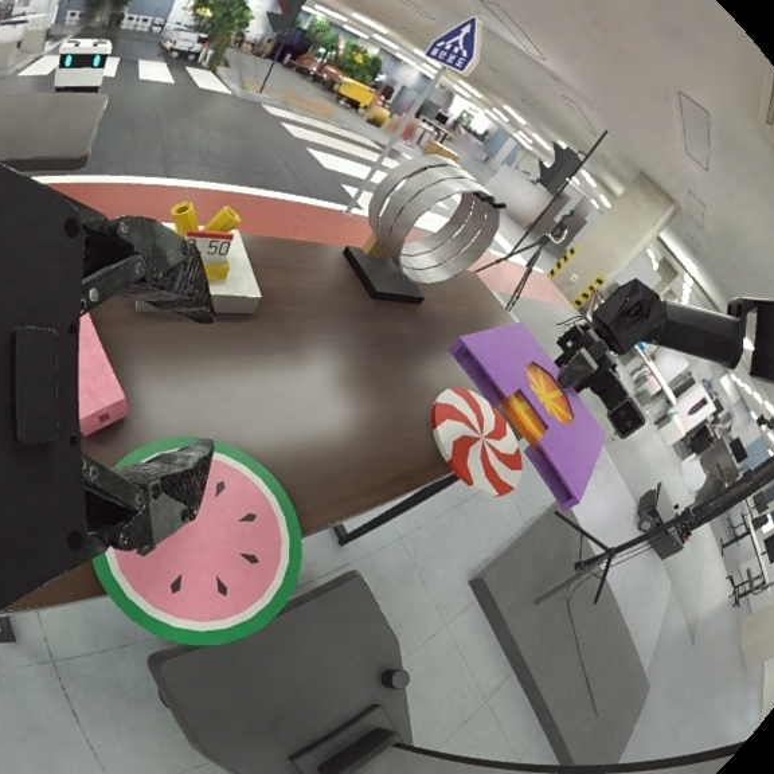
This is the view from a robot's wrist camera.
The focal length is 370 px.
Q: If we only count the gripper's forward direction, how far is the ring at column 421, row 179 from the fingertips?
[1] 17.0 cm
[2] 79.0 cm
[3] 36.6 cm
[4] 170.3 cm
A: [1]
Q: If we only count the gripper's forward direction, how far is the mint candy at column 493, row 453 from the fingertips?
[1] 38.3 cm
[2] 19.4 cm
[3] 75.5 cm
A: [2]
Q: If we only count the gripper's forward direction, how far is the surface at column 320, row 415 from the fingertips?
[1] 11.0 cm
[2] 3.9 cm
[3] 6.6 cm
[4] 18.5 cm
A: [1]
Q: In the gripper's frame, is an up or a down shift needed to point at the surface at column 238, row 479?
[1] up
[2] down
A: [2]
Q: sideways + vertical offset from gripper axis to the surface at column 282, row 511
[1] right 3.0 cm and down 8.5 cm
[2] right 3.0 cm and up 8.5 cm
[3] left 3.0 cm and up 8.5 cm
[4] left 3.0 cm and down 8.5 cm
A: [1]
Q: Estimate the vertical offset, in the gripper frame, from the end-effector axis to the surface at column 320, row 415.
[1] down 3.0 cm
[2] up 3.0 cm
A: [1]
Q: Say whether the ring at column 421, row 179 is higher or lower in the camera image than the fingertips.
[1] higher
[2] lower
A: [1]
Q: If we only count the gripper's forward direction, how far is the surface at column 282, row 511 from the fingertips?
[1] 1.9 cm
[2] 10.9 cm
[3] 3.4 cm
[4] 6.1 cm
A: [3]
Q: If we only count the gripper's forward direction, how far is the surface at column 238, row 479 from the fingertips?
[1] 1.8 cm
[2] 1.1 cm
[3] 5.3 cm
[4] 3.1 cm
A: [4]
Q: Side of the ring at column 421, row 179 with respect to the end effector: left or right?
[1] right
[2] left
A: [1]
